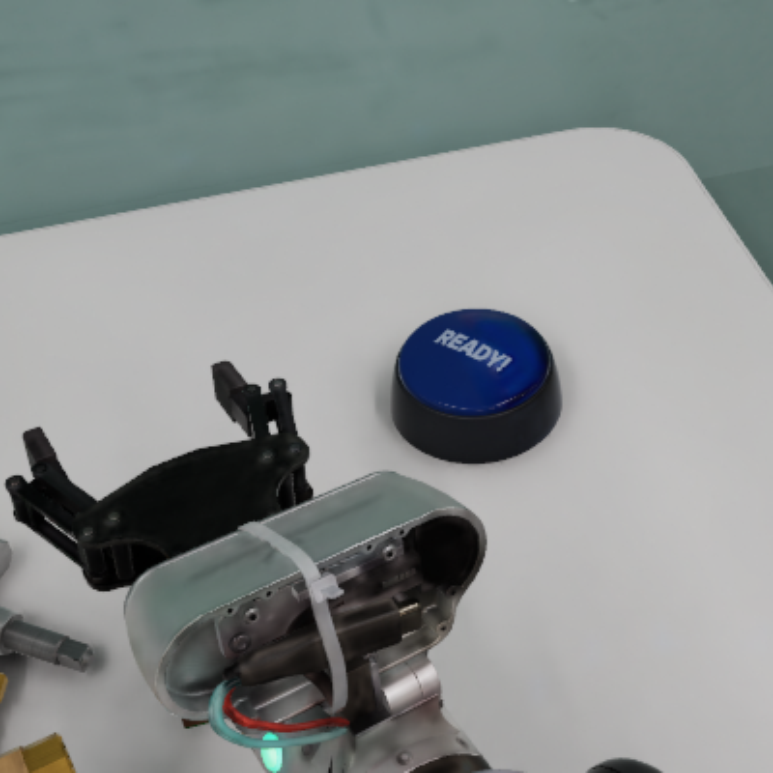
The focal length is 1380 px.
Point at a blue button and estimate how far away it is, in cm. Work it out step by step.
Position in the image: (460, 360)
Edges: (390, 386), (559, 386)
Span in pixels = 559 - 390 = 169 px
True span ≈ 8.4 cm
Distance from the camera = focal length × true span / span in pixels = 1380 × 8.4 / 169 = 68.6 cm
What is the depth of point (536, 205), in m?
0.83
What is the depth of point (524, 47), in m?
0.84
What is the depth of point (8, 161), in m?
0.79
